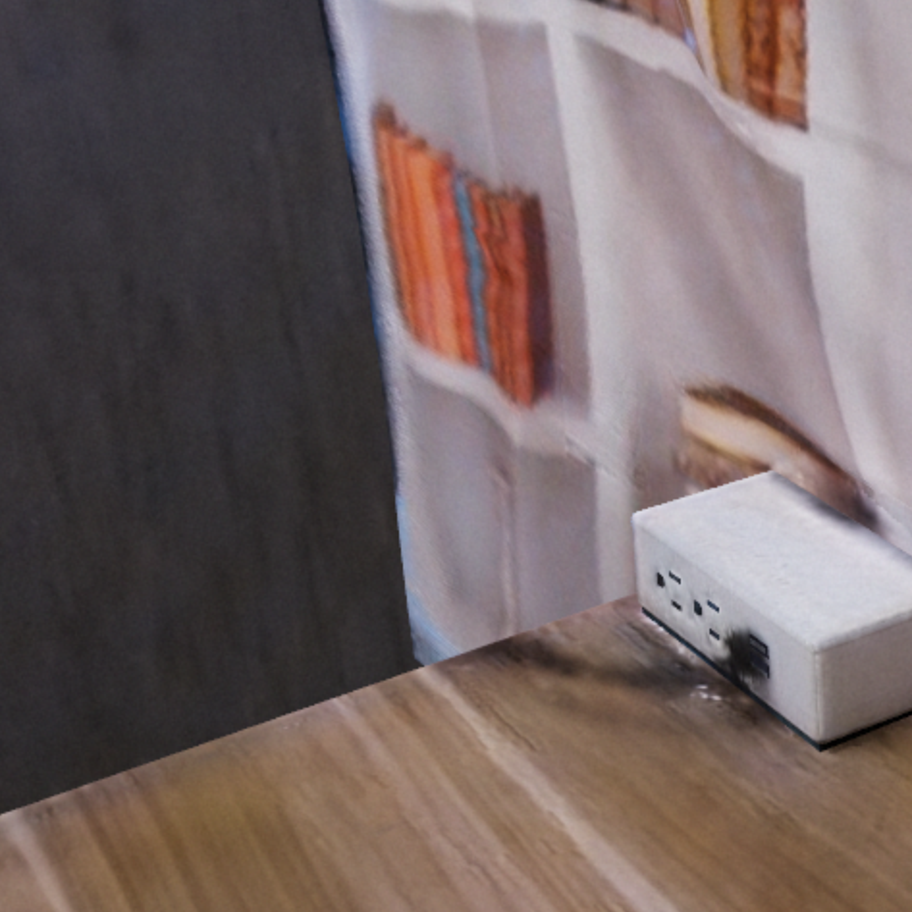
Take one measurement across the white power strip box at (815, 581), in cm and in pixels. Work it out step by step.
Actual size ≈ 8.4 cm
Edges: (734, 686), (861, 524)
Size in the image = √((861 - 734)² + (686 - 524)²) = 206 px
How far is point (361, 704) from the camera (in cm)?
88.6
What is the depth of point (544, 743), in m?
0.849
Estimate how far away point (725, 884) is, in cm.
75.7
